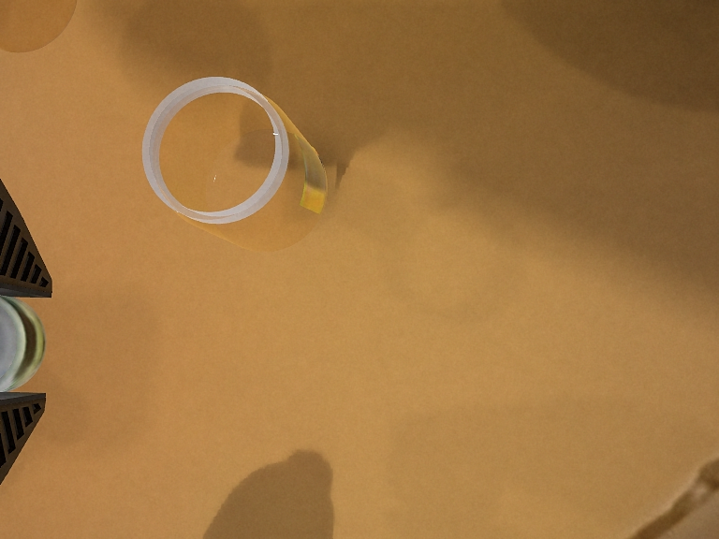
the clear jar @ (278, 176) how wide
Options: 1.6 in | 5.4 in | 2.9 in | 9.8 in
1.6 in
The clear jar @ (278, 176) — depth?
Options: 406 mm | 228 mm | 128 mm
228 mm
